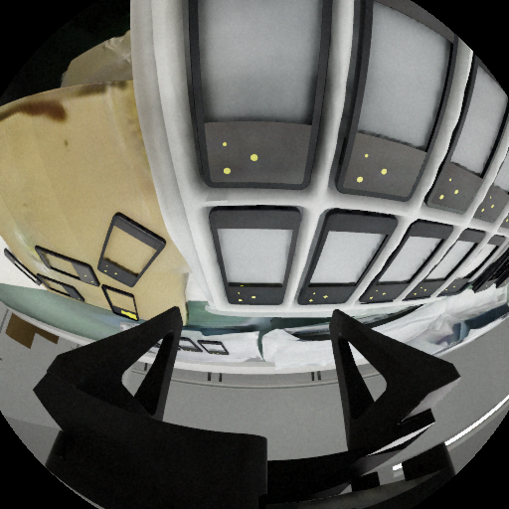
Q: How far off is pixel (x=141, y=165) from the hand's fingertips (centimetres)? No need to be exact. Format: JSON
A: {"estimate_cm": 16}
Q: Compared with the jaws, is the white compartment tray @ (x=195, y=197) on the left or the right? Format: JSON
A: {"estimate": "left"}
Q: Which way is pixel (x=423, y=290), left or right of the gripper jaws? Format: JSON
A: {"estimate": "right"}
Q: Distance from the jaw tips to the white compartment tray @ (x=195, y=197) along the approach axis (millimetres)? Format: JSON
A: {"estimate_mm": 58}
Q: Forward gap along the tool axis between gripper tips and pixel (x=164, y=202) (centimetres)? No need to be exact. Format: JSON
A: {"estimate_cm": 7}
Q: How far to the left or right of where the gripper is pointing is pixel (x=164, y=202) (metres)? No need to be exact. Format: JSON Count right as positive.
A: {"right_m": -0.08}
